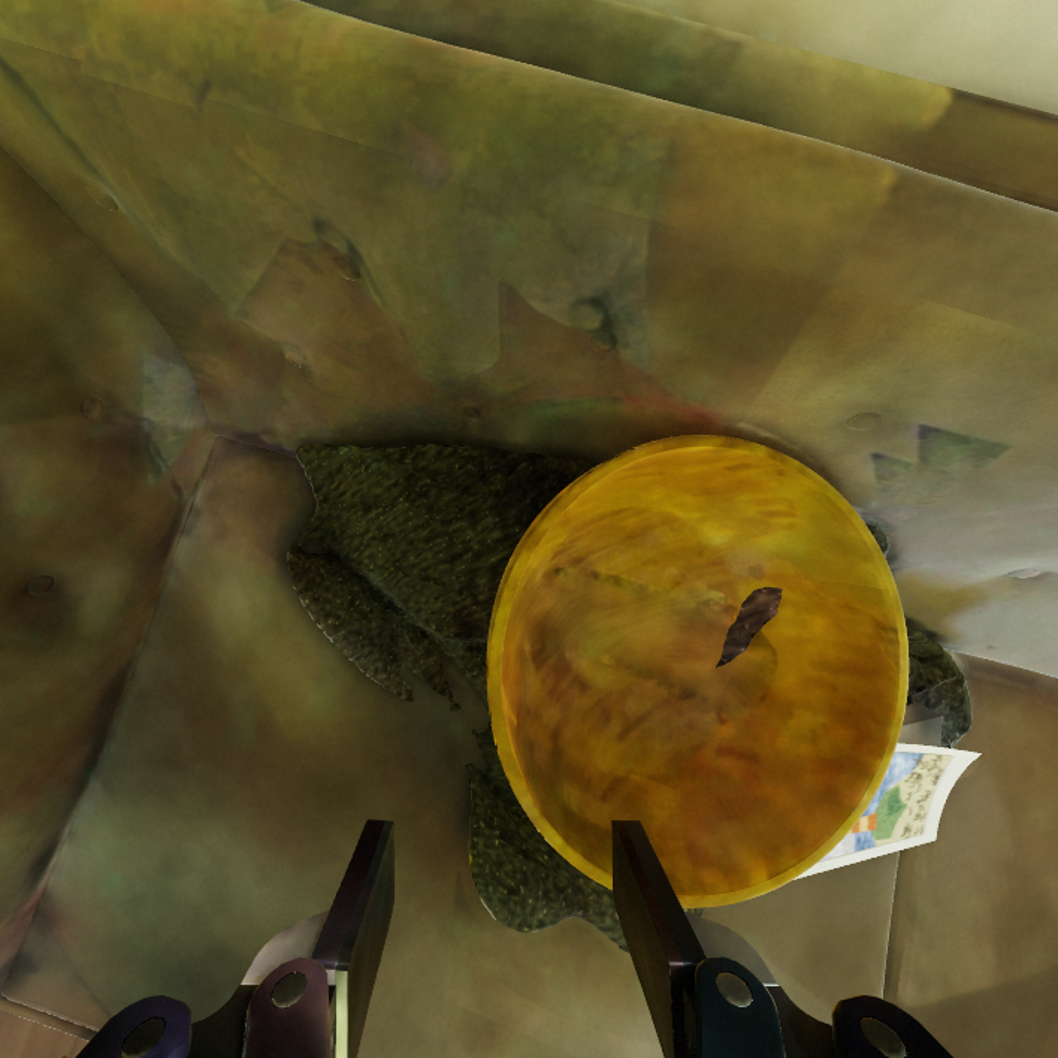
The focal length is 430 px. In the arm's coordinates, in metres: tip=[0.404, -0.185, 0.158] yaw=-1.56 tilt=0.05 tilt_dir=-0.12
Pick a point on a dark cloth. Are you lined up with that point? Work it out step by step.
Dark cloth: pixel (453, 519)
Where the gripper would land: (496, 690)
Error right in the picture ≈ -0.036 m
Error up in the picture ≈ 0.099 m
Picture right, in the arm's axes = (cos(yaw), sin(yaw)) = (cos(-1.56), sin(-1.56)) = (0.011, -1.000)
Picture up, in the arm's axes = (-sin(yaw), cos(yaw)) = (1.000, 0.011)
Move = error right × picture right + error up × picture up = -0.036 × (0.011, -1.000) + 0.099 × (1.000, 0.011) = (0.099, 0.037) m
Goal = tip + move = (0.404, -0.185) + (0.099, 0.037) = (0.503, -0.148) m
Distance to move = √(0.099² + 0.037²) = 0.106 m
Lined up (within 0.02 m)? 0.106 ≥ 0.02, so no
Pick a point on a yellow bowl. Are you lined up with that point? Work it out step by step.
Yellow bowl: pixel (797, 741)
Where the gripper would land: (496, 690)
Error right in the picture ≈ 0.222 m
Error up in the picture ≈ -0.065 m
Picture right, in the arm's axes = (cos(yaw), sin(yaw)) = (cos(-1.56), sin(-1.56)) = (0.011, -1.000)
Picture up, in the arm's axes = (-sin(yaw), cos(yaw)) = (1.000, 0.011)
Move = error right × picture right + error up × picture up = 0.222 × (0.011, -1.000) + (-0.065) × (1.000, 0.011) = (-0.063, -0.223) m
Goal = tip + move = (0.404, -0.185) + (-0.063, -0.223) = (0.341, -0.408) m
Distance to move = √((-0.063)² + (-0.223)²) = 0.232 m
Lined up (within 0.02 m)? 0.232 ≥ 0.02, so no
